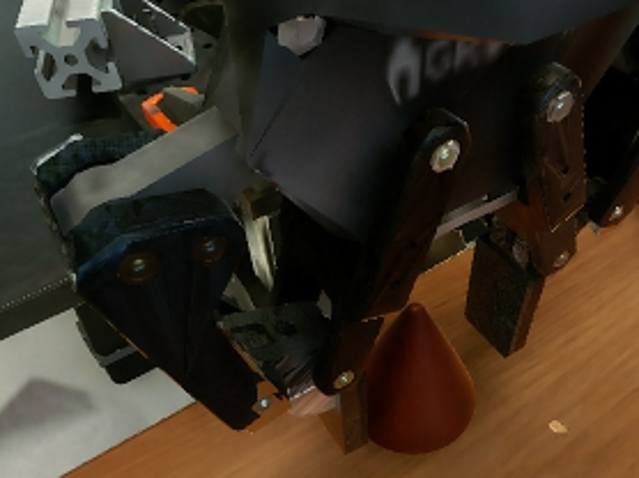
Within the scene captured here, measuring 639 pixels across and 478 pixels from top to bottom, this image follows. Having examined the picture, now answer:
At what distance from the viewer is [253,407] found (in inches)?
4.56

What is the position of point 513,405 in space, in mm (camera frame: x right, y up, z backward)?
(60, -52, -177)

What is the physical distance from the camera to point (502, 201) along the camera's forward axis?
12.3 cm

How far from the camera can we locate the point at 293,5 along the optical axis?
7.0 centimetres

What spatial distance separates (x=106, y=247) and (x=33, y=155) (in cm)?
26.9

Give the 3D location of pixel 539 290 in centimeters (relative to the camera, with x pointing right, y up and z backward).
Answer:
(6.1, -1.4, -15.7)

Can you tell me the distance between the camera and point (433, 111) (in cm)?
9.2

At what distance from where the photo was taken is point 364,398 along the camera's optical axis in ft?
0.470

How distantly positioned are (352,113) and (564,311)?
0.145m

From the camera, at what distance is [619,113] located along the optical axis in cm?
14.0

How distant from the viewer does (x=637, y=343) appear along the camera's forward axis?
0.188 m

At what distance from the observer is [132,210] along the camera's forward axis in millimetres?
83

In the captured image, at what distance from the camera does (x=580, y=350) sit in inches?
7.42

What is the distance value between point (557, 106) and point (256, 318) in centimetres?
7.3

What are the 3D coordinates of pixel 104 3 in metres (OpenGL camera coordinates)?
(-0.108, 0.120, -0.317)

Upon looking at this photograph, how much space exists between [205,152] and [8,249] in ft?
0.711
